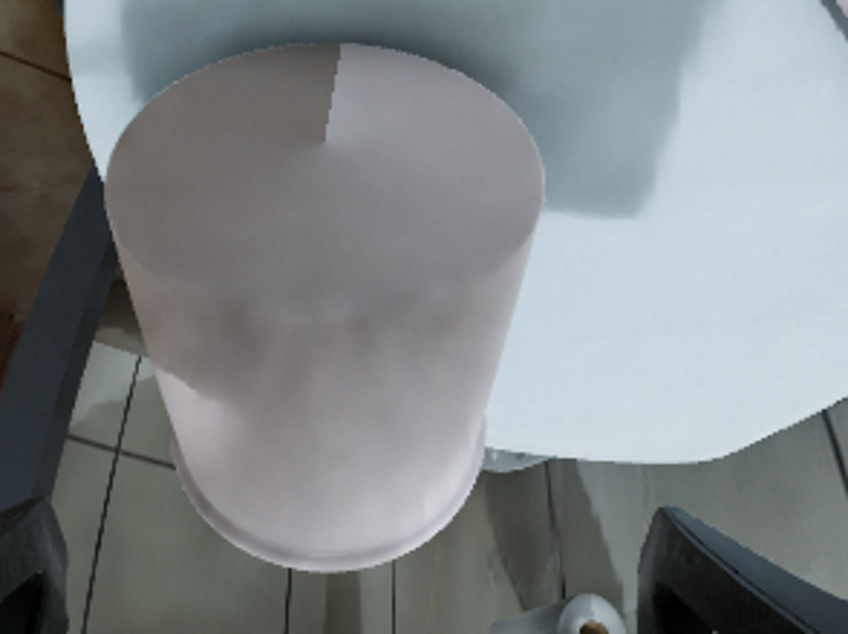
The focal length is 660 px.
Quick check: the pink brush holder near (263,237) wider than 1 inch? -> Yes.
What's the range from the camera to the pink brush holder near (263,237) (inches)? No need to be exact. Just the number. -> 4
